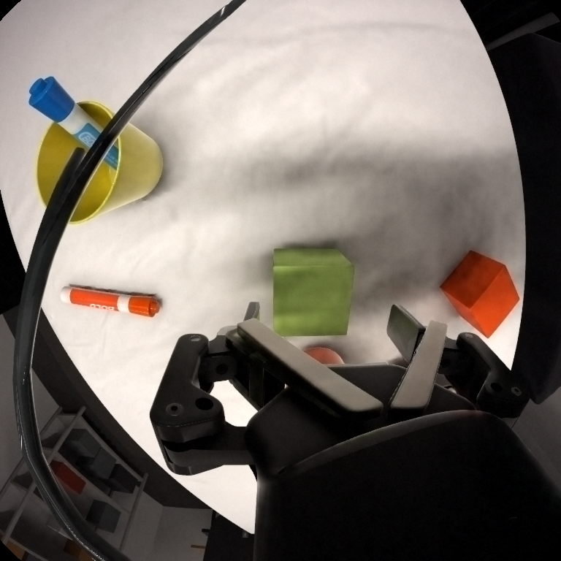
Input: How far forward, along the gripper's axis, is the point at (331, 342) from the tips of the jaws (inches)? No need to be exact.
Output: It's 2 inches.
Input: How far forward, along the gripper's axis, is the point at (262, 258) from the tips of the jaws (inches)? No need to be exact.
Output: It's 2 inches.
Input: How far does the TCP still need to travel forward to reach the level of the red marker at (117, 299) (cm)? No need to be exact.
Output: Around 4 centimetres forward.
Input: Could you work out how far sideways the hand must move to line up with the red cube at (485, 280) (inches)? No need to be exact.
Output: It's 6 inches right.
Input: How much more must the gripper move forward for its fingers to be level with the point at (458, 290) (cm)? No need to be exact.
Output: Roughly 3 centimetres.
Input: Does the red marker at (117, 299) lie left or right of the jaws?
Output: Going by the photo, left.
